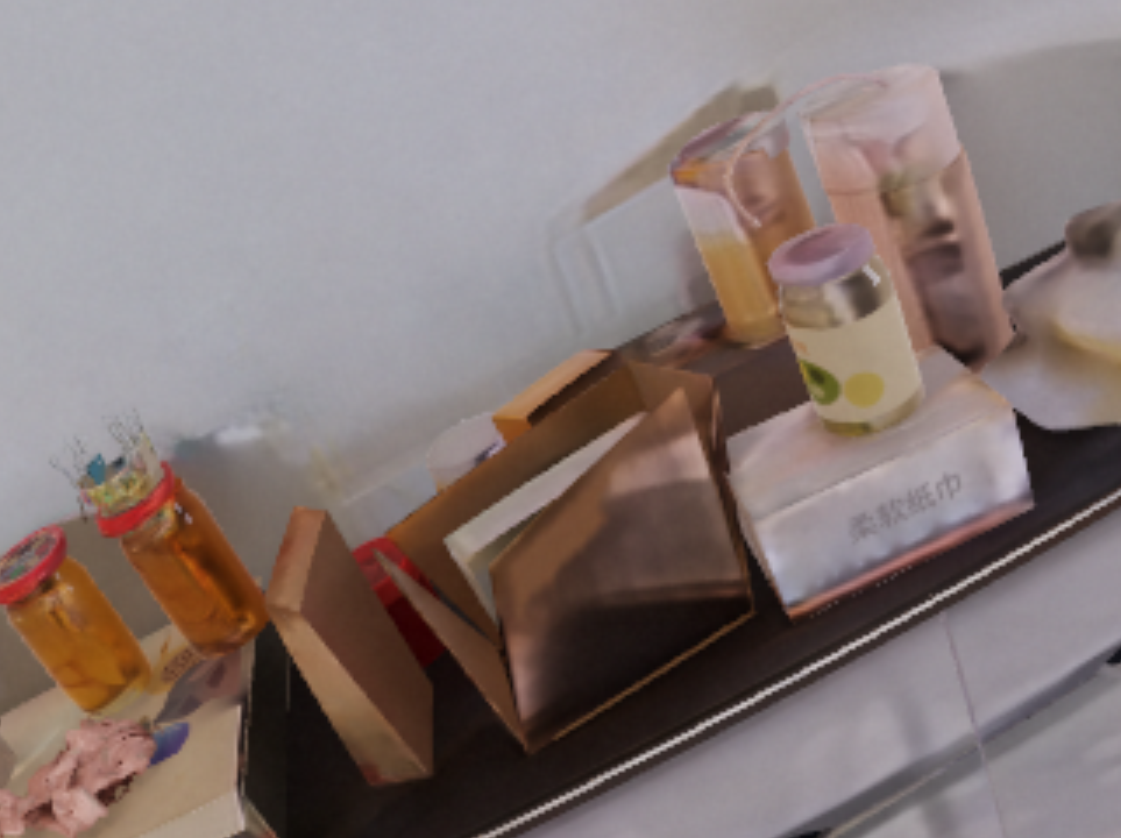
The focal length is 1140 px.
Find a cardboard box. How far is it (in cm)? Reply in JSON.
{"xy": [630, 577], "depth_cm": 70.3}
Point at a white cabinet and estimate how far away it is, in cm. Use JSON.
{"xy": [784, 797], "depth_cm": 73.1}
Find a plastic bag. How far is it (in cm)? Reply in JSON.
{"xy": [1105, 329], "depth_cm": 72.5}
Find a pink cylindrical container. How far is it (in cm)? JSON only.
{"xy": [913, 148], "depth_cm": 72.5}
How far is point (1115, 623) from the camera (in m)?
0.761
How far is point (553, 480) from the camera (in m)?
0.720
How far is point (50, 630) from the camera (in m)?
0.758
